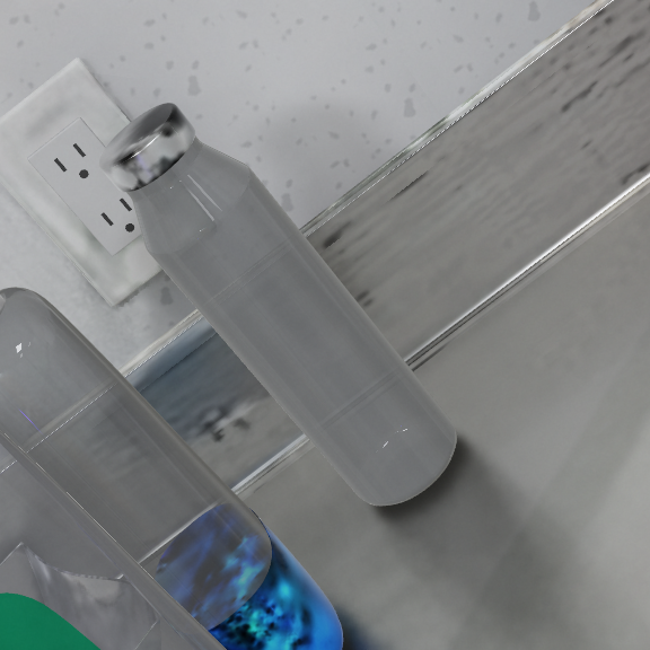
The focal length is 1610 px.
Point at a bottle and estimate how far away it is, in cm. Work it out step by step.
Pixel: (208, 225)
Edges: (127, 124), (429, 486)
Size in pixels = √((429 − 127)² + (486 − 124)²) = 471 px
Real size ≈ 22.4 cm
Depth = focal length × real size ÷ size in pixels = 1610 × 22.4 ÷ 471 = 76.6 cm
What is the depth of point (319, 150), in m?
0.831
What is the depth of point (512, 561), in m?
0.699
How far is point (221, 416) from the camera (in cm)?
87.1
